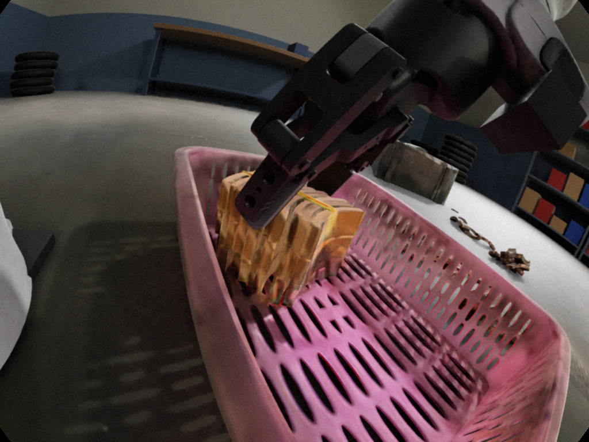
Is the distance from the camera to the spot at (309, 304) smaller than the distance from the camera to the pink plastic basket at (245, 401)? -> No.
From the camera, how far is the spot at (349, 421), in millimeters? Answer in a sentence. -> From where the picture was taken, the spot at (349, 421) is about 91mm away.
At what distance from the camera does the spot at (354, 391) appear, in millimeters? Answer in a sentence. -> The camera sees the spot at (354, 391) at a depth of 108mm.
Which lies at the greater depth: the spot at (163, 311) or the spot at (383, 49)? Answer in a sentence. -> Given the spot at (163, 311) and the spot at (383, 49), the farther one from the lens is the spot at (163, 311).
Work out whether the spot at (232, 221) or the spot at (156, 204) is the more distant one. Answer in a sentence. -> For the spot at (232, 221) versus the spot at (156, 204), the deeper object is the spot at (156, 204).
